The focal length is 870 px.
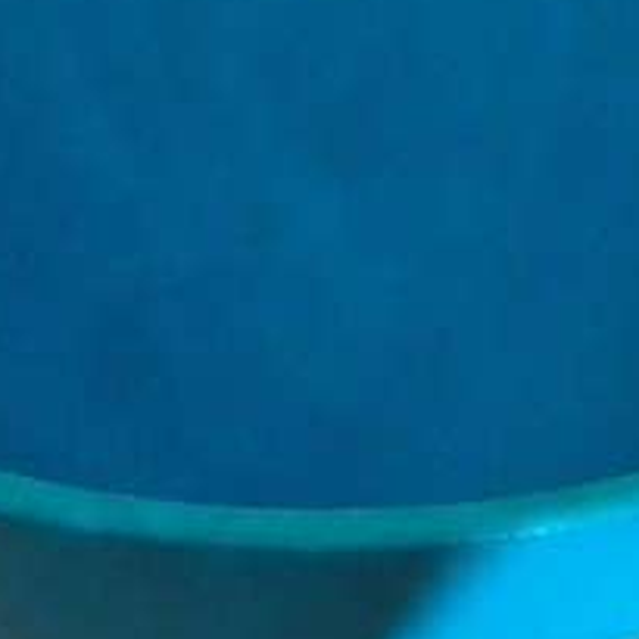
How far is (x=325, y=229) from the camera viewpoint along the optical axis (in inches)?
4.82

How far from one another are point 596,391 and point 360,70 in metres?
0.048

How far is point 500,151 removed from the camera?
10.7 cm

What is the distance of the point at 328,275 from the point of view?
4.96 inches

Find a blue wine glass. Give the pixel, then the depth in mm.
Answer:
(82,235), 106 mm

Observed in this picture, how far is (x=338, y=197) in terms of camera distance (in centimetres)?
12.0

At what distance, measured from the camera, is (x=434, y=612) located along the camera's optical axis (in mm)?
31

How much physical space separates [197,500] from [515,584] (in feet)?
0.332

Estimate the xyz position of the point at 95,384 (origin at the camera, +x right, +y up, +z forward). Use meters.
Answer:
(-0.028, -0.008, 0.114)

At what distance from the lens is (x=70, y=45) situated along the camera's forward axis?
91 mm

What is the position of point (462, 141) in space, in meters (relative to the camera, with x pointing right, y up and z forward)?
(0.018, 0.023, 0.109)

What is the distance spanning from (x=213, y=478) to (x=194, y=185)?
4.2cm

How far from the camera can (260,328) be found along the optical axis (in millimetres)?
128

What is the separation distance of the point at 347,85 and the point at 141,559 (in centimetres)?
8.9

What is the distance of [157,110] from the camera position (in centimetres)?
10.4
